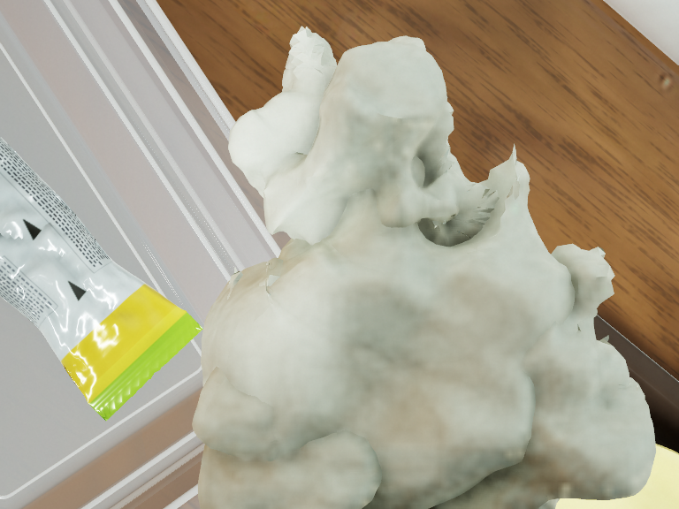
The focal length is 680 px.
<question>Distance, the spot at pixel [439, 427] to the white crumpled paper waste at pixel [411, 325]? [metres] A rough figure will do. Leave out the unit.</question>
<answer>0.01</answer>
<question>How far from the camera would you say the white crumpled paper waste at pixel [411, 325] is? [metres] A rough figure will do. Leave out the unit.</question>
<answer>0.07</answer>
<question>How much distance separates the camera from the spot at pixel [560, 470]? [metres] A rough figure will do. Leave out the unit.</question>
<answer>0.07</answer>
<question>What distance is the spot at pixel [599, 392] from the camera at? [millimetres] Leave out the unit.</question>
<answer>72</answer>
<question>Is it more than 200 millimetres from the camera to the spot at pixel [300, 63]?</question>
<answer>no</answer>
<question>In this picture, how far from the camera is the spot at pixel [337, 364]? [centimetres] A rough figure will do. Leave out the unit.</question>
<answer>7</answer>
